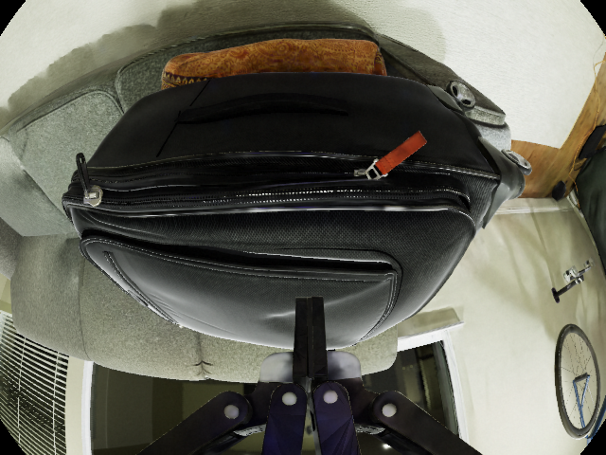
Can you tell me the distance from the gripper's fingers to the black suitcase at (161, 203) in metres?
0.131
Please say if the surface at (324, 172) is on the left or right of the tool.
right
you're the gripper. is the surface at (329, 185) less than 0.061 m from your fingertips? Write 1 for yes and 0 for no.
0
